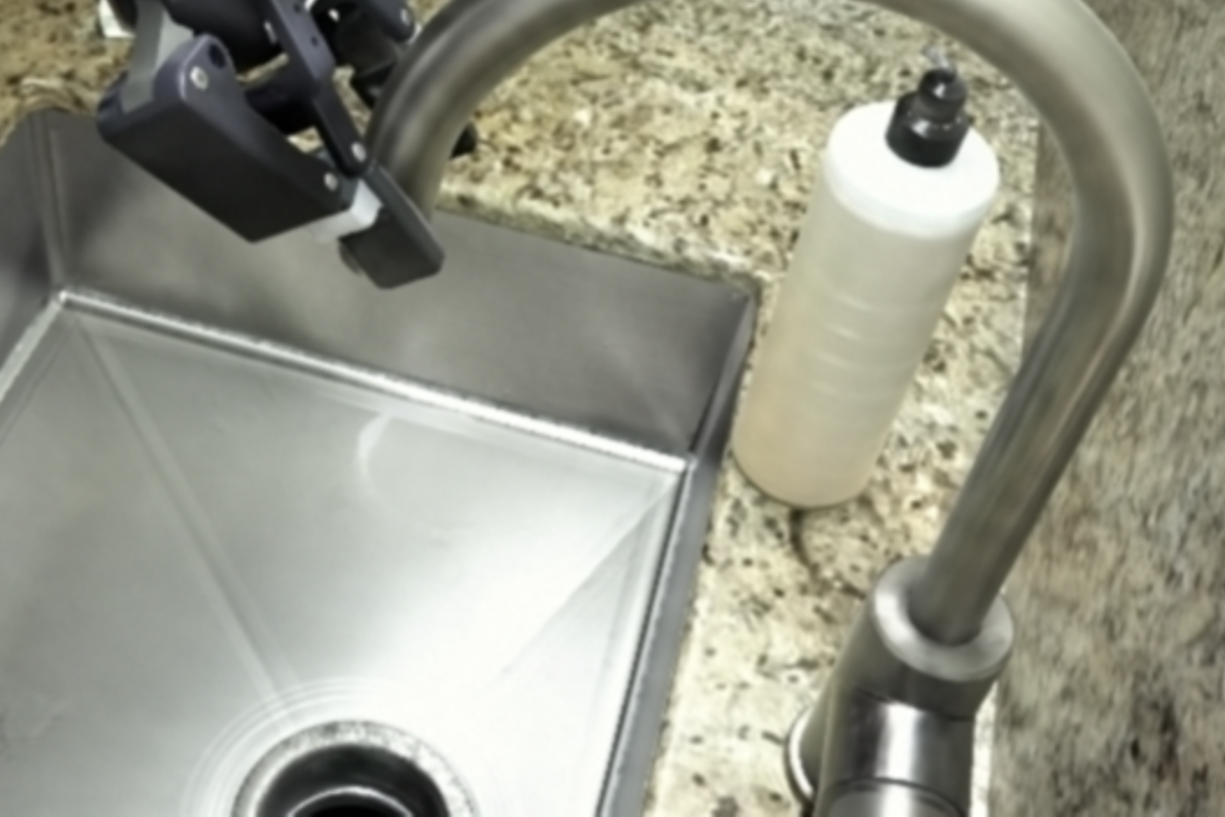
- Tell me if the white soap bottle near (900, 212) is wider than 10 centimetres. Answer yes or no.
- no
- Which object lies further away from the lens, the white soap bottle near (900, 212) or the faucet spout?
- the white soap bottle
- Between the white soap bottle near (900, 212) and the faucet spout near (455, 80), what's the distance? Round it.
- 23 centimetres
